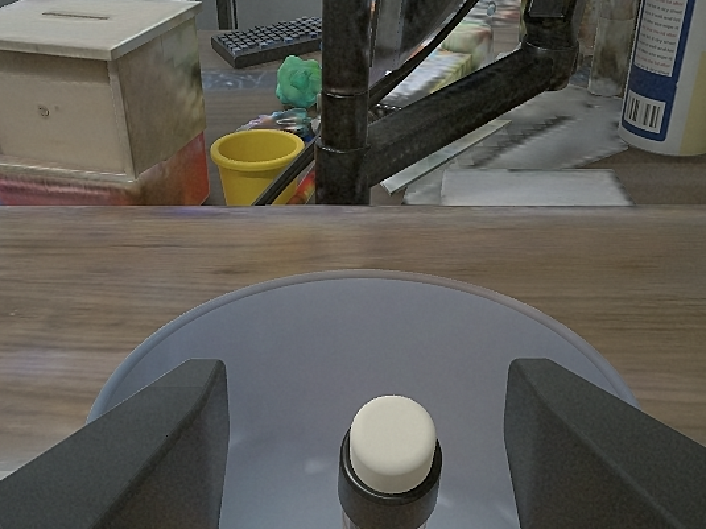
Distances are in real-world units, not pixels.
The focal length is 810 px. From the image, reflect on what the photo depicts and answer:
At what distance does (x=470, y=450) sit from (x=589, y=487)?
108 mm

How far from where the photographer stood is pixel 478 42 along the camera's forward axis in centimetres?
104.7

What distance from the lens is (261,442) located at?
172mm

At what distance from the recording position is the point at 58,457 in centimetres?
6.3

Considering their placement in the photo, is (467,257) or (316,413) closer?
(316,413)

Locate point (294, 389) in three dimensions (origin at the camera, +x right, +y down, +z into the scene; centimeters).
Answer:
(-1.2, 2.6, 17.0)

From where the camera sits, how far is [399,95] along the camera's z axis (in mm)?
915

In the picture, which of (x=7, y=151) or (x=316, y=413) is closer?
(x=316, y=413)

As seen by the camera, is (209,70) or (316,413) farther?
(209,70)

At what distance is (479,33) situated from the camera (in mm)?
1045

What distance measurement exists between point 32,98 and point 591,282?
1.417 feet

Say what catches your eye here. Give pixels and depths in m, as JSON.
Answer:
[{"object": "keyboard", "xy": [297, 32], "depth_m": 1.183}, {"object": "wooden box", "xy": [147, 82], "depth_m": 0.614}, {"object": "wipes canister", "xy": [661, 119], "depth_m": 0.829}]

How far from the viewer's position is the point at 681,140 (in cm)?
83.2

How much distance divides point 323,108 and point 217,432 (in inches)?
20.54

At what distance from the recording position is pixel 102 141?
0.614 m

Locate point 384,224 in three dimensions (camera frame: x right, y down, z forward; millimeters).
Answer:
(21, -26, 538)

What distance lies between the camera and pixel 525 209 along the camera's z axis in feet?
1.827

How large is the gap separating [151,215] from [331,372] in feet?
1.337
